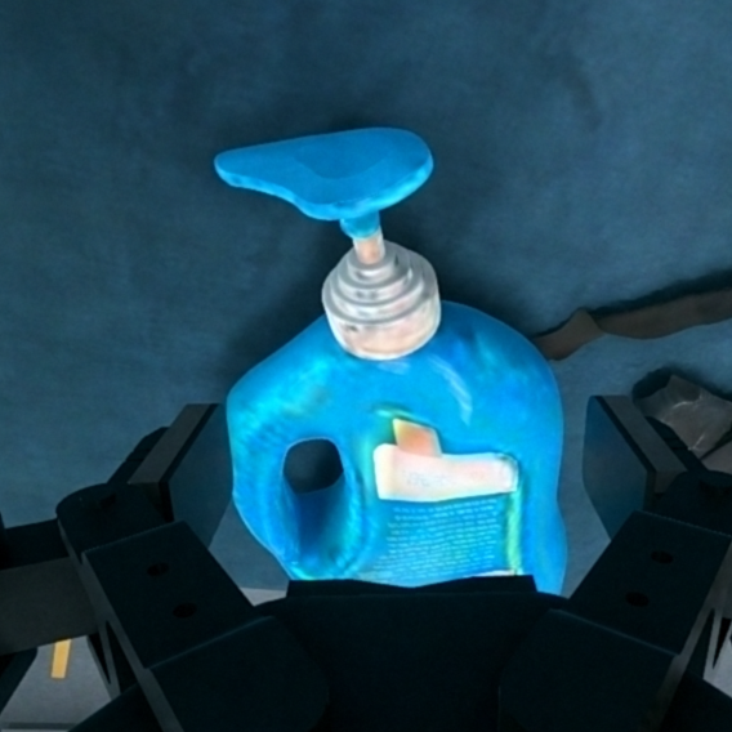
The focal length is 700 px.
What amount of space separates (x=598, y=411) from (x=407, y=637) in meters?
0.08

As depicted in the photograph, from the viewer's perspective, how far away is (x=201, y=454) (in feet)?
0.43

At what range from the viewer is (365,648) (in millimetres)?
74

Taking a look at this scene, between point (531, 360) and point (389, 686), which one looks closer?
point (389, 686)

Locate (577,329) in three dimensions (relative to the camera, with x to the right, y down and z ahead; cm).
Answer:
(8.2, -1.4, 26.6)

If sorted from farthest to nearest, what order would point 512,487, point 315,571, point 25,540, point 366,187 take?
point 315,571, point 512,487, point 366,187, point 25,540

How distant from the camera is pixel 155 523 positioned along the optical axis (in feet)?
0.33

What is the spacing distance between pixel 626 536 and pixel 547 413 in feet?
0.53

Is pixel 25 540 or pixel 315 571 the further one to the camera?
pixel 315 571

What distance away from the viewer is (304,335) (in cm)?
22.9

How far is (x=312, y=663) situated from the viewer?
0.06 meters

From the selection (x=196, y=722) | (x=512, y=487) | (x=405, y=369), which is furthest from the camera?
(x=512, y=487)

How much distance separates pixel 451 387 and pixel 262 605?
144mm

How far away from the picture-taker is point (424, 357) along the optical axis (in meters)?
0.22

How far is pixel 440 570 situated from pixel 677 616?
24.4cm

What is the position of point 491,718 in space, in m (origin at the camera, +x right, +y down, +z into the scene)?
(0.012, 0.033, 0.063)

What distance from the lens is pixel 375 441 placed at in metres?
0.24

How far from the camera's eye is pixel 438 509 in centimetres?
26.2

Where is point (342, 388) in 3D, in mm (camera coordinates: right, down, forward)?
(-8, 8, 227)

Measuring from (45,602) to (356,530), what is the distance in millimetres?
187

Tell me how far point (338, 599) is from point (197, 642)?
2.0 cm

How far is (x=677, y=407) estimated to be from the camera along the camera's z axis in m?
0.29

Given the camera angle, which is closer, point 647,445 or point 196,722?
point 196,722
